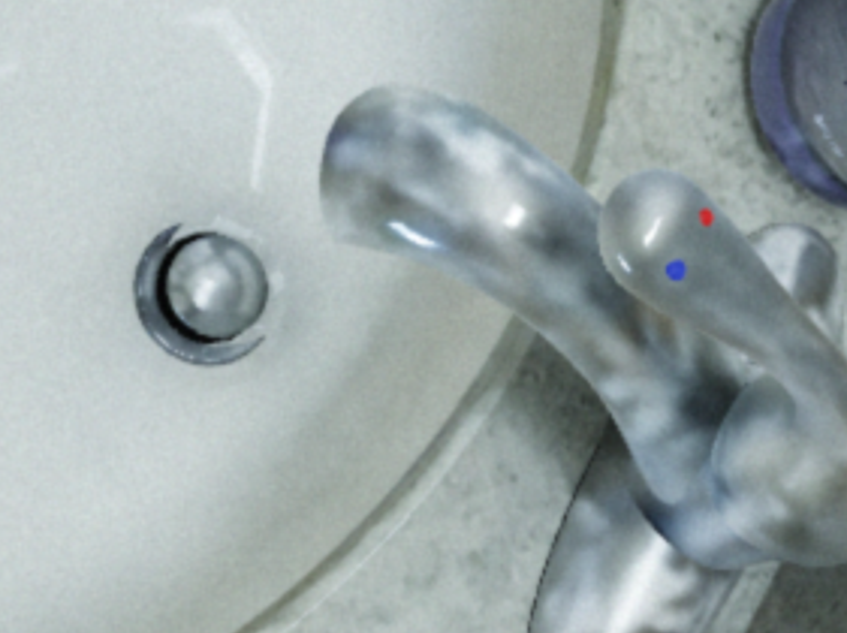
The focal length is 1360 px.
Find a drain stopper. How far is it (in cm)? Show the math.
Position in the image: (212, 299)
Endpoints: (218, 235), (218, 336)
Size in the image = 336 − 235 = 101 px
True size ≈ 3.6 cm
Depth = focal length × true size ÷ size in the image = 1360 × 3.6 ÷ 101 = 48.5 cm
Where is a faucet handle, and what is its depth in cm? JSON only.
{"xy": [833, 465], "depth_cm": 28.3}
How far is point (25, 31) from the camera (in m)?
0.448
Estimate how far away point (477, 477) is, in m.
0.361
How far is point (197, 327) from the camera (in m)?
0.474
